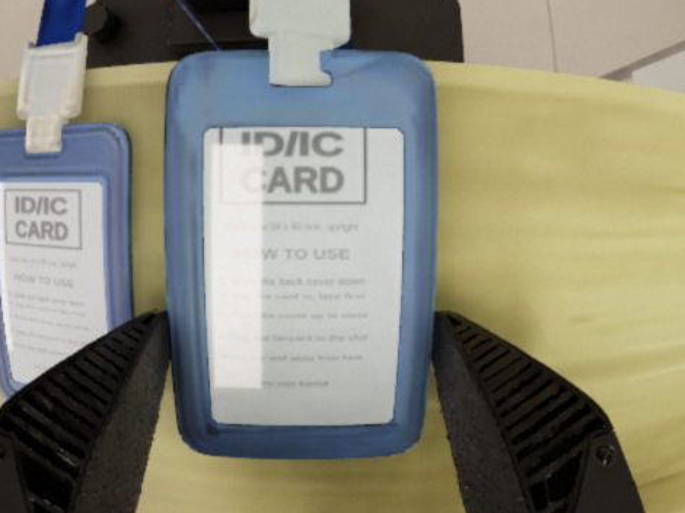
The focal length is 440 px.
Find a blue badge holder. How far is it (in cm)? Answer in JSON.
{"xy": [334, 366], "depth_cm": 10.7}
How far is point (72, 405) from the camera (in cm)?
7.4
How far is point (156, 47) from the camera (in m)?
0.593
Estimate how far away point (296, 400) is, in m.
0.107
